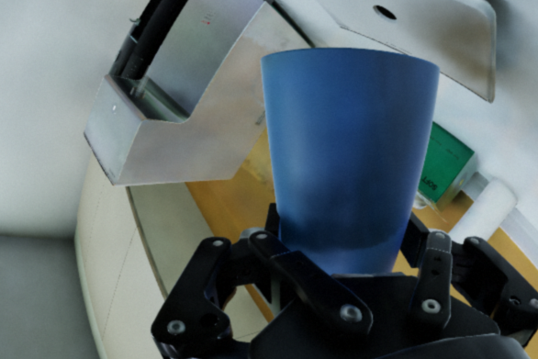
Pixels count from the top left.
- To center the silver dispenser on the gripper's axis, what sideways and vertical motion is required? Give it in cm.
- left by 17.1 cm, then up by 5.2 cm
- What's the remaining forward stroke to the silver dispenser? Give it in cm.
- 29.8 cm
